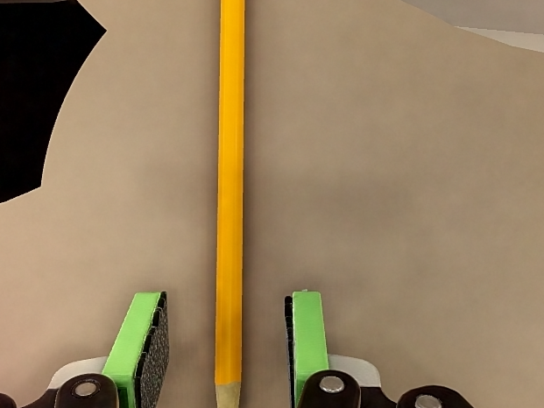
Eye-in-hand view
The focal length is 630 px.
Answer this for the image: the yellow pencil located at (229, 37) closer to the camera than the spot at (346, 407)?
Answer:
no
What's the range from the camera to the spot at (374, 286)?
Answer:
18.6 cm
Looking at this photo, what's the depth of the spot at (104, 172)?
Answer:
19.2 cm
